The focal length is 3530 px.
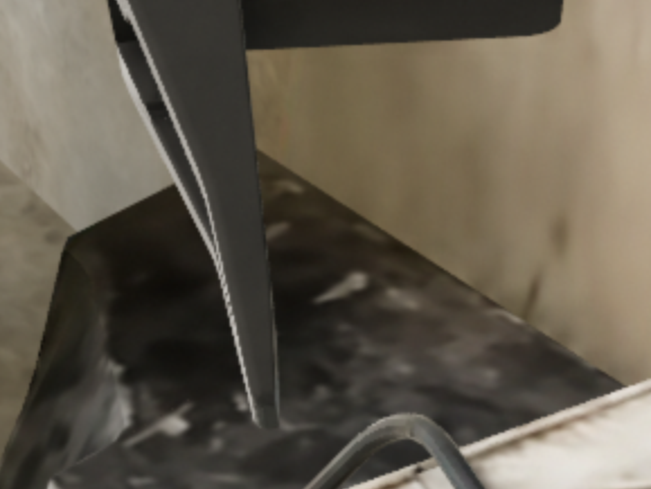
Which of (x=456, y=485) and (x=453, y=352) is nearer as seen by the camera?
(x=456, y=485)

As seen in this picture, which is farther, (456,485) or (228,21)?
(456,485)

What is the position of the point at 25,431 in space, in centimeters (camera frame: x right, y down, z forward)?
(-8.7, 5.4, 102.8)

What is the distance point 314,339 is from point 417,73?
117 millimetres

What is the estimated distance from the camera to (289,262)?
1027 mm

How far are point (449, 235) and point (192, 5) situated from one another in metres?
0.570

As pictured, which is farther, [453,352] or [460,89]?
[460,89]

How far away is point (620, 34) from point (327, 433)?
5.36 inches

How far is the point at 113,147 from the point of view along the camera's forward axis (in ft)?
4.187

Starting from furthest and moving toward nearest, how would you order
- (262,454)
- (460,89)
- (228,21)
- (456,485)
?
(460,89) > (262,454) > (456,485) > (228,21)

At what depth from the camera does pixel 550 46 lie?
1002 mm

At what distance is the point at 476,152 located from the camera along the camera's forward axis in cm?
105.5

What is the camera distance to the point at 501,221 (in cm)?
105.4

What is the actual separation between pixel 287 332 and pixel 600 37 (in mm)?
121

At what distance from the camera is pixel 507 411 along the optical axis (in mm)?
961

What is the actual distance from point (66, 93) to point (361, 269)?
302 millimetres

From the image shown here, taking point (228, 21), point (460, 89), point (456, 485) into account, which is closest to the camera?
point (228, 21)

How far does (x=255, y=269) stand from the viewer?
0.518m

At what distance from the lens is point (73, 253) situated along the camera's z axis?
1031 mm

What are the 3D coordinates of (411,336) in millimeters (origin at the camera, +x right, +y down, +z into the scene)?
(24, 26, 993)

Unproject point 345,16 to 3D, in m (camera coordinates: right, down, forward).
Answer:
(0.003, -0.037, 0.571)

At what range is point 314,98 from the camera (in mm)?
1135

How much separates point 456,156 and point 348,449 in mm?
288
